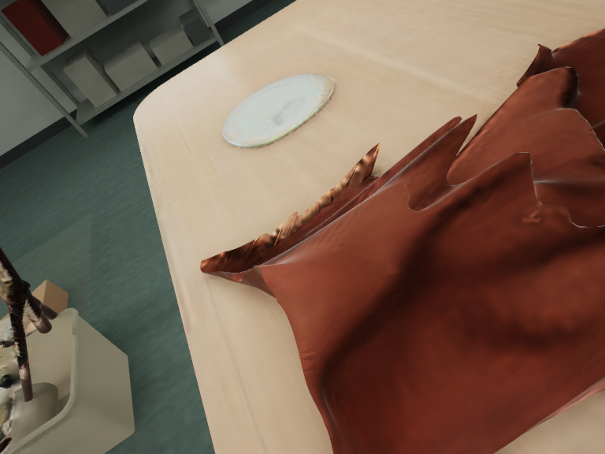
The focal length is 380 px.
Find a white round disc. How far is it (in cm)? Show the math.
Position in the image: (268, 109)
Edges: (226, 140), (329, 78)
Size in pixels = sqrt((329 - 226)**2 + (140 - 78)**2) = 120 px
True size ~ 8.2 cm
Depth = focal length * true size / size in pixels = 380 * 8.2 / 120 = 26.0 cm
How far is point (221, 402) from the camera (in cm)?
13.6
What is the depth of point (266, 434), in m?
0.123
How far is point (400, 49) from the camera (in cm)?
25.2
